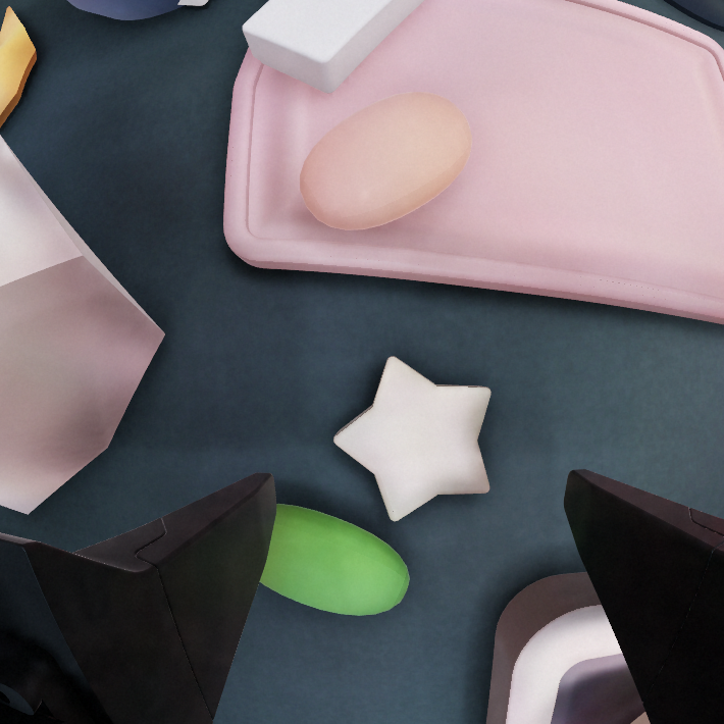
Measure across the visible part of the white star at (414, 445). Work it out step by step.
Real size ~ 4.7 cm
Edges: (347, 423), (485, 469)
Size in pixels = sqrt((485 - 347)**2 + (469 - 423)**2) = 145 px
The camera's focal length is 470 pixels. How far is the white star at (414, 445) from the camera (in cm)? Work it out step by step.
Distance from the camera = focal length * real size / size in pixels = 470 * 4.7 / 145 = 15.2 cm
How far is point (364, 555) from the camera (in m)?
0.140
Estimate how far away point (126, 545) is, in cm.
6.0
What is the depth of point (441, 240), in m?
0.151
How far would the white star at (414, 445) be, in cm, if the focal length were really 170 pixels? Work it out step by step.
Distance from the camera = focal length * real size / size in pixels = 170 * 4.7 / 145 = 5.5 cm
